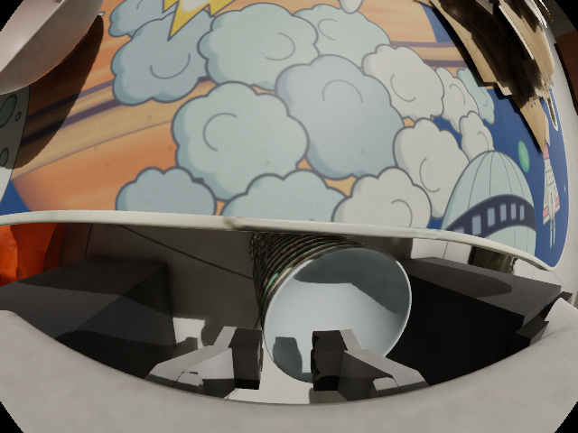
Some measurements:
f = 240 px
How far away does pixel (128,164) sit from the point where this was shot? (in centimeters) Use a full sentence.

In this image, the depth of pixel (128,164) is roughly 5.9 centimeters.

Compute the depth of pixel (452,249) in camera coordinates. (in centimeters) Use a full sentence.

In camera coordinates, pixel (452,249) has a depth of 40.3 centimeters.

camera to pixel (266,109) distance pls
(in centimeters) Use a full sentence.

The depth of pixel (266,109) is 6.7 centimeters.

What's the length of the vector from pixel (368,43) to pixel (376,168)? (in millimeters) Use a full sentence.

The distance separating pixel (368,43) and pixel (376,168) is roughly 53 millimeters.

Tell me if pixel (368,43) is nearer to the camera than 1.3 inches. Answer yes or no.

no

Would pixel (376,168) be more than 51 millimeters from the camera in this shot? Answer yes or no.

yes

